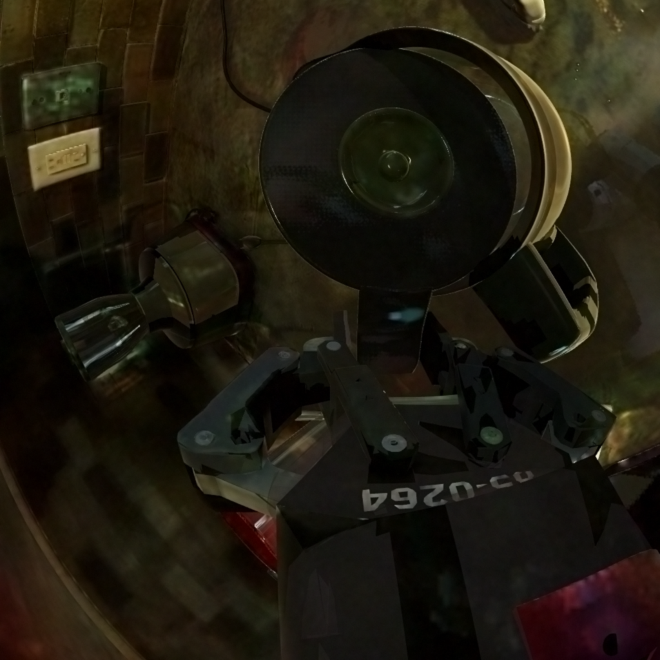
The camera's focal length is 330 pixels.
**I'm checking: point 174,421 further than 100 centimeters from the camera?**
no

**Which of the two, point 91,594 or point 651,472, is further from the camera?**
point 91,594

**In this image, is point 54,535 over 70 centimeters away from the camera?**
no

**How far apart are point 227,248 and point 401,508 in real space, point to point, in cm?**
47.4

